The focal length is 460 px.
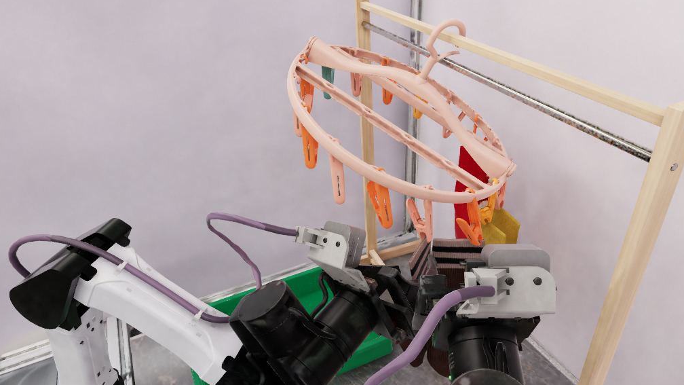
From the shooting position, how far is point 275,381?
0.488 metres

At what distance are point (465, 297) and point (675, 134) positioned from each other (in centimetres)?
20.0

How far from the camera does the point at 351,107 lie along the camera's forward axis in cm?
62.0

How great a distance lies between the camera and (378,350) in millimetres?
871

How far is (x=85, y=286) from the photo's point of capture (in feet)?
1.562

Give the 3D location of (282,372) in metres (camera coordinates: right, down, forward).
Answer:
(-0.060, 0.181, 0.465)

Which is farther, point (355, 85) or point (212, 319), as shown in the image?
point (355, 85)

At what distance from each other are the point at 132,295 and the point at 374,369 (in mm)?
522

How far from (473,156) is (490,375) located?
38.0 cm

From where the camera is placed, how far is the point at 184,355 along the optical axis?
50.2 cm

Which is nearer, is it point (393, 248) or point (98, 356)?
point (98, 356)

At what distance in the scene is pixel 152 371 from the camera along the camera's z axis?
887mm

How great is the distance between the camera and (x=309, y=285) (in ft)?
3.358

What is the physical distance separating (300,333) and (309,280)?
1.871 ft

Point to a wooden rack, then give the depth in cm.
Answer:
(674, 147), 33.5 cm

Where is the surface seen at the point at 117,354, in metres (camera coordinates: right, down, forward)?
(-0.449, 0.323, 0.926)

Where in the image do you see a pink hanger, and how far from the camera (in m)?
(318, 51), 0.658 m

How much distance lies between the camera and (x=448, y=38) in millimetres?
575

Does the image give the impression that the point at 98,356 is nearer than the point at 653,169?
No
